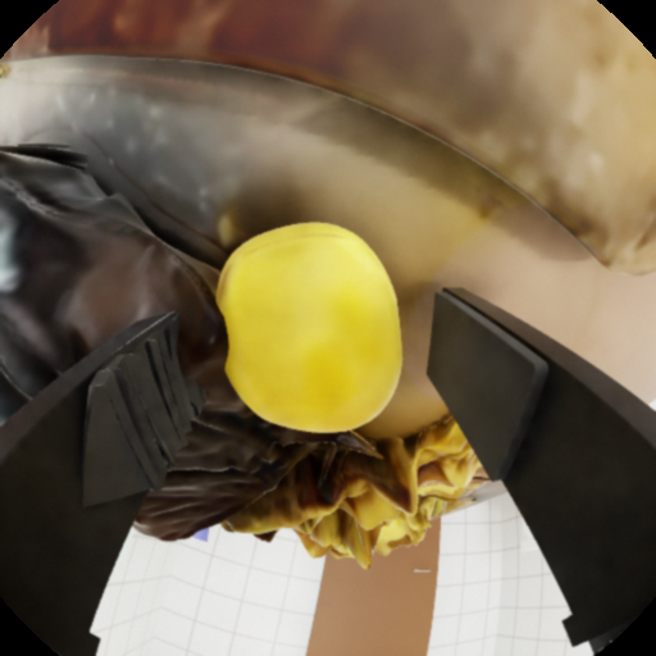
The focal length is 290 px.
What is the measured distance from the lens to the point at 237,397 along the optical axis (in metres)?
0.092

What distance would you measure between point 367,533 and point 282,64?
0.836ft

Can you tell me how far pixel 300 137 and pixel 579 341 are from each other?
13.6cm

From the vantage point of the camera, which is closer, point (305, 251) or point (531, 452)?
point (531, 452)

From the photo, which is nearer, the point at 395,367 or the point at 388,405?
the point at 395,367

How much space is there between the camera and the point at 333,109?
0.198 feet

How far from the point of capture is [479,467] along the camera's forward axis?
0.193 m

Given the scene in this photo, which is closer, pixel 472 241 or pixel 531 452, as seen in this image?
pixel 531 452

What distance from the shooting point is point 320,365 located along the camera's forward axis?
0.064 metres

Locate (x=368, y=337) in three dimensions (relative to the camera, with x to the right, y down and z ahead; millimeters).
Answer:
(9, 2, 66)

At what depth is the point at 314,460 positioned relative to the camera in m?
0.198

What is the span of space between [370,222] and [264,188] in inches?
1.32

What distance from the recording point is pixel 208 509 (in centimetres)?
13.0

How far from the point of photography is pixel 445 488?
0.192m

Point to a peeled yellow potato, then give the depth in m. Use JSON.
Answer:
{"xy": [337, 305], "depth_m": 0.062}

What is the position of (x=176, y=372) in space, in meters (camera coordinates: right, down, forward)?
(-0.036, 0.010, 0.062)

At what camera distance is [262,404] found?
71mm

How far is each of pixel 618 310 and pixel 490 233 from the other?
3.04 inches
